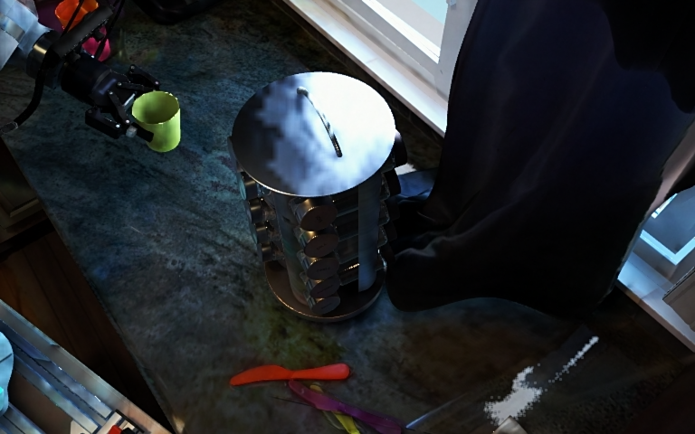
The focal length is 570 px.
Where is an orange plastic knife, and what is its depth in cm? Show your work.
Position in the image: (265, 372)
Endpoints: (233, 376), (350, 370)
Apparent size = √((350 − 233)² + (376 − 370)²) = 117 px
Real size ≈ 16.9 cm
Distance from the camera = focal length × real size / apparent size = 570 × 16.9 / 117 = 82.3 cm
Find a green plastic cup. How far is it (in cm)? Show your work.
Position in the image: (154, 109)
Endpoints: (155, 91), (155, 150)
Apparent size = 150 − 91 = 59 px
Real size ≈ 10.1 cm
Distance from the camera = focal length × real size / apparent size = 570 × 10.1 / 59 = 97.6 cm
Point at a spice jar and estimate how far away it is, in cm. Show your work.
Position in the image: (308, 209)
Endpoints: (296, 219), (332, 201)
Apparent size = √((332 − 296)² + (219 − 201)²) = 40 px
Real size ≈ 4.4 cm
Distance from the camera = focal length × real size / apparent size = 570 × 4.4 / 40 = 62.7 cm
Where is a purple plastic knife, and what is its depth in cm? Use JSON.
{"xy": [297, 389], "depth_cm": 80.7}
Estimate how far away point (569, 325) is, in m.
0.871
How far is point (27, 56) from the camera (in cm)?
90.0
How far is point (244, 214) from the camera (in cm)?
97.7
